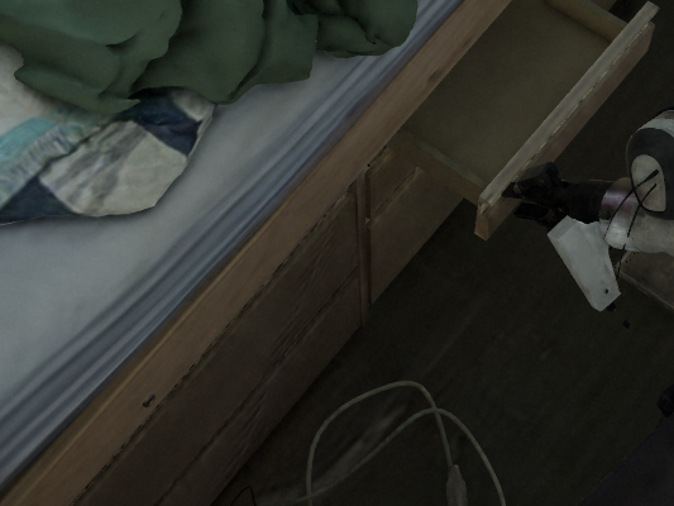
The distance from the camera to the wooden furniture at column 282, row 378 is 228 cm.
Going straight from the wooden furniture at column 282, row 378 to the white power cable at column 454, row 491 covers 33 cm.
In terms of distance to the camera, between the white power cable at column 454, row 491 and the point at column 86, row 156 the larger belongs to the white power cable at column 454, row 491.
